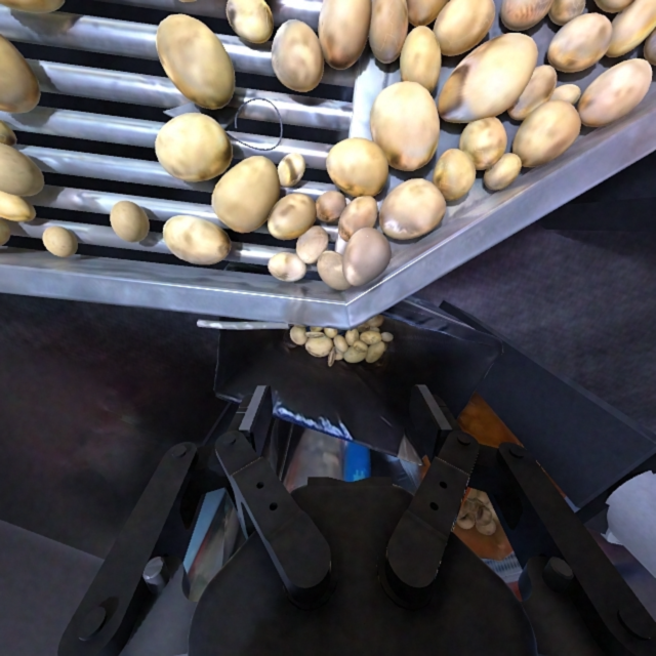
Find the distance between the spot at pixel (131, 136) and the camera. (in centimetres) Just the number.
22.4
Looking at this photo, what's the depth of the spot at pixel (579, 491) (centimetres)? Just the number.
39.3
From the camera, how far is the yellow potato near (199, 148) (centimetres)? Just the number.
19.3
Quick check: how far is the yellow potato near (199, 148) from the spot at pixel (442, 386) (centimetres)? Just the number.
44.2
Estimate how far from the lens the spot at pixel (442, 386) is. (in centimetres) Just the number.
43.0
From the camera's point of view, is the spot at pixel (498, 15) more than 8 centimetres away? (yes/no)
Yes.
